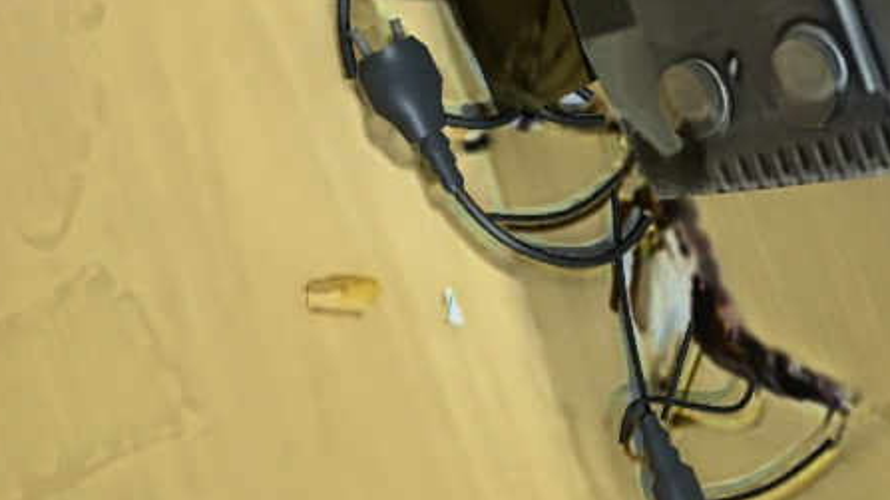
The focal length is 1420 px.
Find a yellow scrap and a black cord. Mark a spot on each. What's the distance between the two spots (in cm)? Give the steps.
Yellow scrap: at (357, 301), depth ≈ 46.9 cm
Black cord: at (650, 401), depth ≈ 51.6 cm
Difference in the image plane ≈ 10.6 cm
Depth difference = 51.6 - 46.9 = 4.7 cm
Straight-line distance = sqrt(difference in the image plane^2 + depth difference^2) = sqrt(10.6^2 + 4.7^2) = 11.6 cm
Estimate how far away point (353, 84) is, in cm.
48.4
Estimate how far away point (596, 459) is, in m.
0.512
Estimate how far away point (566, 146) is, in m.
0.528
